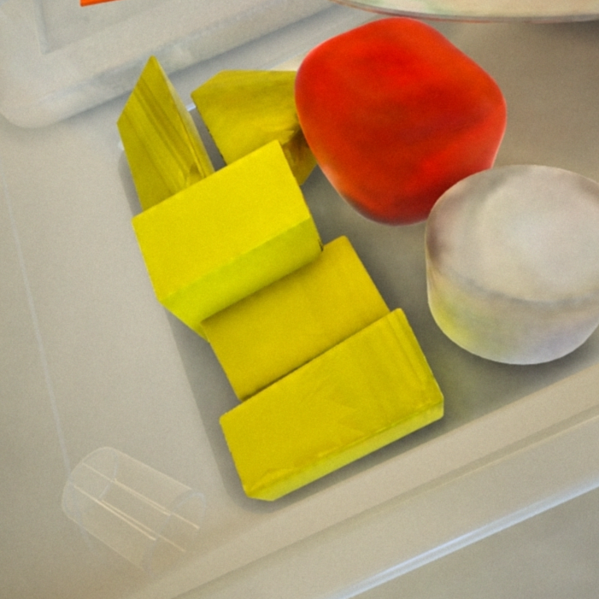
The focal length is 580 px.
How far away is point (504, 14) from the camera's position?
155 millimetres

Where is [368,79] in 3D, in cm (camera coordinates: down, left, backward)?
(-5.6, -1.7, -14.6)

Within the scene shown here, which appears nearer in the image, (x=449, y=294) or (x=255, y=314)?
(x=449, y=294)

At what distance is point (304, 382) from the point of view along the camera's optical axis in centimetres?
15.3

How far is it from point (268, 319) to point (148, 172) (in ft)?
0.240

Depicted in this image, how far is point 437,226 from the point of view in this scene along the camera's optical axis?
0.132 meters

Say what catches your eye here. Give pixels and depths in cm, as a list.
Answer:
- toy pepper (377, 84): 14.5 cm
- whitish cylinder (536, 235): 12.6 cm
- yellow block (280, 447): 14.8 cm

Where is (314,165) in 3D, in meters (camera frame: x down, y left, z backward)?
(-0.047, -0.005, -0.203)

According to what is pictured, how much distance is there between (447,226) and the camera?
0.132 meters

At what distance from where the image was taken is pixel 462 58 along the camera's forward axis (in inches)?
5.64

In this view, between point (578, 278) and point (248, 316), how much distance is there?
85 millimetres

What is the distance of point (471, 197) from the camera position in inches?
5.24

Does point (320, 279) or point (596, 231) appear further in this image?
point (320, 279)

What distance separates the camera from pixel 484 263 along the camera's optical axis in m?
0.127

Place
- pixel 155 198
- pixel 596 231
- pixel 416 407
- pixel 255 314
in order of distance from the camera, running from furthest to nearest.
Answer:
pixel 155 198
pixel 255 314
pixel 416 407
pixel 596 231

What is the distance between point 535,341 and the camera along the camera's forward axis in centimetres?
14.1

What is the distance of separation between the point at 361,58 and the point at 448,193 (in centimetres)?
4.5
